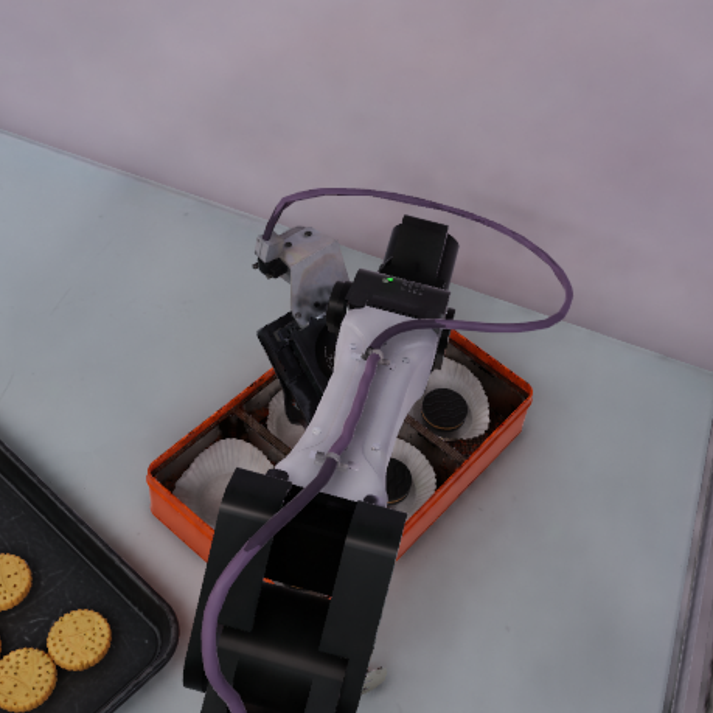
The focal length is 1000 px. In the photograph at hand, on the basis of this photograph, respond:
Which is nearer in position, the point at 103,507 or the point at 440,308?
the point at 440,308

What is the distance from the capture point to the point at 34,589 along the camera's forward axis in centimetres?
84.9

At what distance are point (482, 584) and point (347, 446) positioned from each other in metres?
0.397

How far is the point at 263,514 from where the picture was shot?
497 millimetres

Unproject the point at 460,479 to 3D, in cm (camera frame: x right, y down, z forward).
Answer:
(9.5, 11.2, 90.5)

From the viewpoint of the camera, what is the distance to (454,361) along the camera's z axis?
39.26 inches

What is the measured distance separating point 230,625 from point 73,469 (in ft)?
1.508

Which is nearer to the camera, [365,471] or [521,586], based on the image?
[365,471]

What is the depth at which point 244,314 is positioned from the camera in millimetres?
1055

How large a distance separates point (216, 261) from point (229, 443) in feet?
0.831

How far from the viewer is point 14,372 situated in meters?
0.986

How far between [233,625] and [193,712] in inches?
13.01

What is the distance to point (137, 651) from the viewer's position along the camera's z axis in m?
0.823

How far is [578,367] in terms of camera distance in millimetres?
1048

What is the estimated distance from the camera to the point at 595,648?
0.854 meters

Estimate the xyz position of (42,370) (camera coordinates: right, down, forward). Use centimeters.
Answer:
(-30.2, 1.3, 98.9)

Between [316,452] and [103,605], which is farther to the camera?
[103,605]

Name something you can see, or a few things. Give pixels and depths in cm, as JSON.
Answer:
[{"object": "round tan cookie", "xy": [19, 684], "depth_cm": 78.8}, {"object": "orange box", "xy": [499, 437], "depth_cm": 93.2}]
